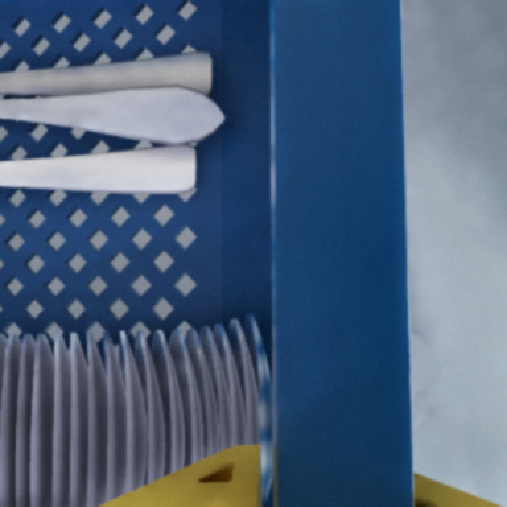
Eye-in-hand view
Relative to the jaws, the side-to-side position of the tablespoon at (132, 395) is 41 mm left.
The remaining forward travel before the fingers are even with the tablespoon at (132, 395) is 50 mm.
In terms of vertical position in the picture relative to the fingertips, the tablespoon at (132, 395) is further up.
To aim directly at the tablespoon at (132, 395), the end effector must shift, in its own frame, down.
